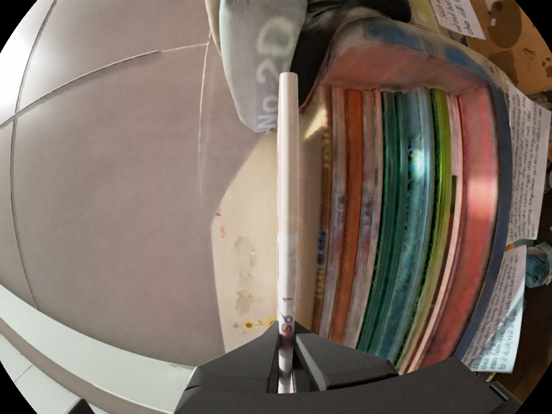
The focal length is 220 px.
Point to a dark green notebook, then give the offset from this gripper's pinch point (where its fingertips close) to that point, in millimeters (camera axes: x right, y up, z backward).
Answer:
[388,191], offset (61, 78, -6)

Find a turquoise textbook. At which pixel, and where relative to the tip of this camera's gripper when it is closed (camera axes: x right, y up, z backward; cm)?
(420, 216), offset (7.5, 6.4, 0.7)

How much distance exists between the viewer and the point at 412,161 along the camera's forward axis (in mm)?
108

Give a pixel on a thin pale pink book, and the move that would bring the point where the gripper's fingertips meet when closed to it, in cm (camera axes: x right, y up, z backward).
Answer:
[451, 251], offset (10.5, 4.2, 0.6)

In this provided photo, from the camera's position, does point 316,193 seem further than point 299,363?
Yes

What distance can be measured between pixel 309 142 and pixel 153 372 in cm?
46.8

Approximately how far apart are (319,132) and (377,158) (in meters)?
0.037

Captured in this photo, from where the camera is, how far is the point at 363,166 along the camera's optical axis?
117 mm

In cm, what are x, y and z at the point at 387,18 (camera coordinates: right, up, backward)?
(5.0, 8.5, -6.2)

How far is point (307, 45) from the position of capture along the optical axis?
8.8cm

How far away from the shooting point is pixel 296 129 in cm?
6.8

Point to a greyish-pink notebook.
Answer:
(370, 204)

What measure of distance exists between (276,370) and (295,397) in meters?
0.063

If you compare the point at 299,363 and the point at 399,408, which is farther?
the point at 299,363

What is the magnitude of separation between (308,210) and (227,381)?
0.443 feet

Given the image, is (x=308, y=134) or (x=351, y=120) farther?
(x=308, y=134)

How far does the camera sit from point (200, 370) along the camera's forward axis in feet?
0.129

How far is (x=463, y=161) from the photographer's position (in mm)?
95

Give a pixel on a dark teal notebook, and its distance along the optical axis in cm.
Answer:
(400, 228), 11.6 cm

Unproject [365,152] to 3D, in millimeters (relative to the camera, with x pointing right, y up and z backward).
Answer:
(52, 31, -116)

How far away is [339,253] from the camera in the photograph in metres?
0.123

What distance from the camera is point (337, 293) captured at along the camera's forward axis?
130 mm
